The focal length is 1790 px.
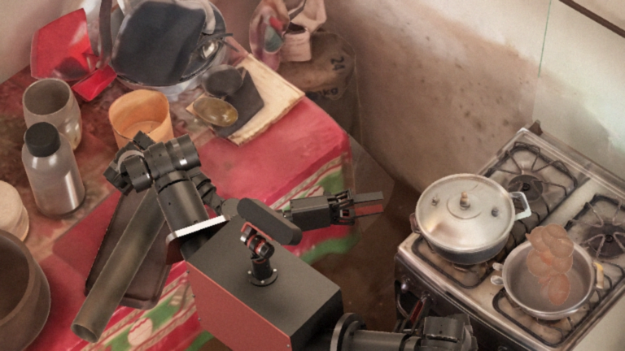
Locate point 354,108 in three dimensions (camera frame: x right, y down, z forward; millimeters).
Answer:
(132, -211, 5616)

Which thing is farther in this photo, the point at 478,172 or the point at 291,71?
the point at 291,71

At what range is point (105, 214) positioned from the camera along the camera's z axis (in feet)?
15.892

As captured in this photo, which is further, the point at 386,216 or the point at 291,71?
the point at 386,216

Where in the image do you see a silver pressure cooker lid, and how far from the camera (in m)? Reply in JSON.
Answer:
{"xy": [485, 202], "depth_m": 4.473}

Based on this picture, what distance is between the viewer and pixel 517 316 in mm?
4452

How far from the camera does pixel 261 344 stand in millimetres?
3948

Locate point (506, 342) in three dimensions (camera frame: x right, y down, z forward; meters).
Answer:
(0.481, 0.415, 4.437)

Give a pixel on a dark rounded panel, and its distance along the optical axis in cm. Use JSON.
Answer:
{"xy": [155, 28], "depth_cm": 507.4}

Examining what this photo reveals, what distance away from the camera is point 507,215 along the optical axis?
4.469 metres

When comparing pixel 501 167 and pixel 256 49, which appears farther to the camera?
pixel 256 49

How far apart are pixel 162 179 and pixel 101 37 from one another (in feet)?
3.203

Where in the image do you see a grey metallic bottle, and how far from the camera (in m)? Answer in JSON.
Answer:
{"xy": [43, 140], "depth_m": 4.647}

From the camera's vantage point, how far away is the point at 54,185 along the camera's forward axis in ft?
15.528

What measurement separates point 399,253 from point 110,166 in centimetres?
77.5

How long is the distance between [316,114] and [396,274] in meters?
0.591

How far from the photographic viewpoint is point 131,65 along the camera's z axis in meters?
5.025

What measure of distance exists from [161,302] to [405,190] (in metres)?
1.336

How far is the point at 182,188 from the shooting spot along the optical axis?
13.458 feet

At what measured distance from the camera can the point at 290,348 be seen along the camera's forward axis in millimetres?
3843
